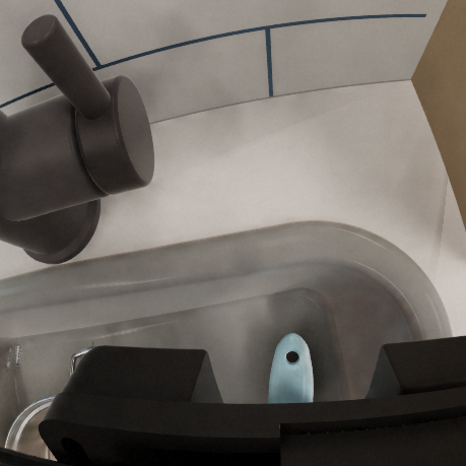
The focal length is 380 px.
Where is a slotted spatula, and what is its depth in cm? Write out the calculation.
Location: (285, 388)
Edge pixels: (271, 368), (312, 368)
Apparent span = 312 - 271 = 41 px
True span ≈ 1.7 cm
Distance = focal length * true span / apparent span = 380 * 1.7 / 41 = 15.8 cm
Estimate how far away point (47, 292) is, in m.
0.11
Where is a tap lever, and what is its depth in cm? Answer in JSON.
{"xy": [115, 101], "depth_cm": 7.1}
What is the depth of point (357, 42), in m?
0.11
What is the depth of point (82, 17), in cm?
7.2
